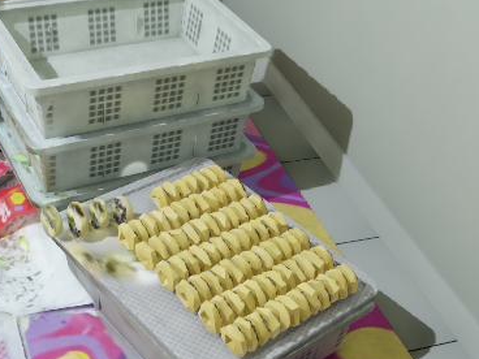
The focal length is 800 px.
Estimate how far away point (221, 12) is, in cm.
218.7
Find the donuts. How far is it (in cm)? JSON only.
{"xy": [208, 271], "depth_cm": 169.5}
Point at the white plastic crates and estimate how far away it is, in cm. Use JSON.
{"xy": [77, 43], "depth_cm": 224.6}
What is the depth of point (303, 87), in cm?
260.0
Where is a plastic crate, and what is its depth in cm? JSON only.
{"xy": [190, 139], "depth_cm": 210.4}
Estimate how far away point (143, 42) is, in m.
2.347
